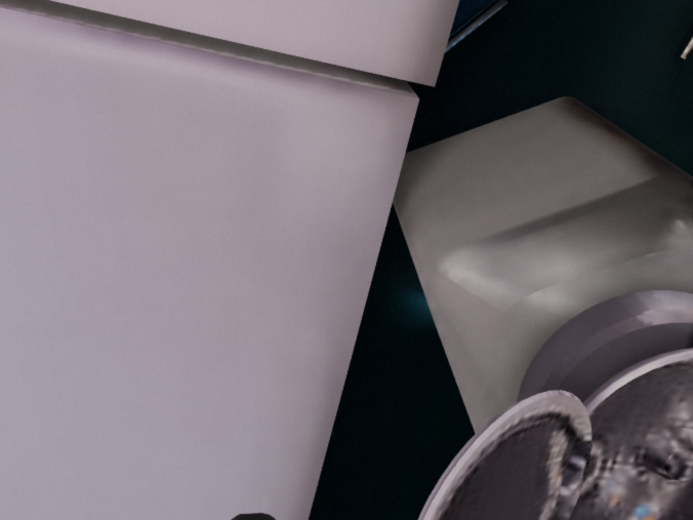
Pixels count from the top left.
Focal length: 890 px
1. Which of these two is further from the camera: point [546, 449], point [417, 172]?
point [417, 172]
2. Say the depth of point [391, 191].
19.3 cm
3. In this picture, how far from the camera is point [313, 174]?
19.1 cm
4. So how far is point [277, 391] from point [460, 461]?
10.4 cm
